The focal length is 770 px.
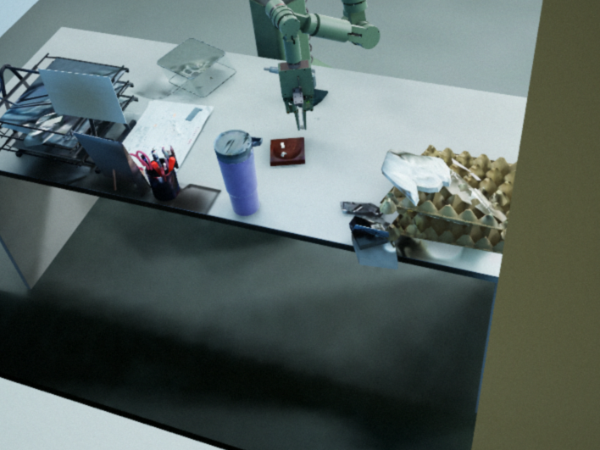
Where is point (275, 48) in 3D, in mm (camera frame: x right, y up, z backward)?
(-87, 617, -2707)

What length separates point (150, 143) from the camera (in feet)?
7.88

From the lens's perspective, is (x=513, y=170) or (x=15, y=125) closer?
(x=513, y=170)

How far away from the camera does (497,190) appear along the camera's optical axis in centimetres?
191.8

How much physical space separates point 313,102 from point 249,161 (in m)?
0.53

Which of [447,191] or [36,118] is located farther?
[36,118]

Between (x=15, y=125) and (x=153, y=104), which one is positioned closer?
(x=15, y=125)

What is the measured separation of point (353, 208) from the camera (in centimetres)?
212.1

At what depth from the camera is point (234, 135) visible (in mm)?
2021

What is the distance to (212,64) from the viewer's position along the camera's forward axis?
251.9 centimetres

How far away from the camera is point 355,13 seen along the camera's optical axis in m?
2.25

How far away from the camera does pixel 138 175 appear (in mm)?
2189

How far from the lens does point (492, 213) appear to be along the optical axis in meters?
1.88

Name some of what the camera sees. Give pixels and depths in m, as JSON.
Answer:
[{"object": "crumpled white sheet", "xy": [406, 178], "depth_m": 1.916}, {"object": "brown wooden block", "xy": [292, 147], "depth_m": 2.309}, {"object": "purple tumbler", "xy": [244, 169], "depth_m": 2.018}]

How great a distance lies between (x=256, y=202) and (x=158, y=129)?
509 millimetres

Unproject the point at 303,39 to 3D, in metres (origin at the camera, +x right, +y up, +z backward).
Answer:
(0.014, 0.659, -2.747)

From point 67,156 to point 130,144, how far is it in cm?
20.3

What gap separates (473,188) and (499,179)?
97 mm
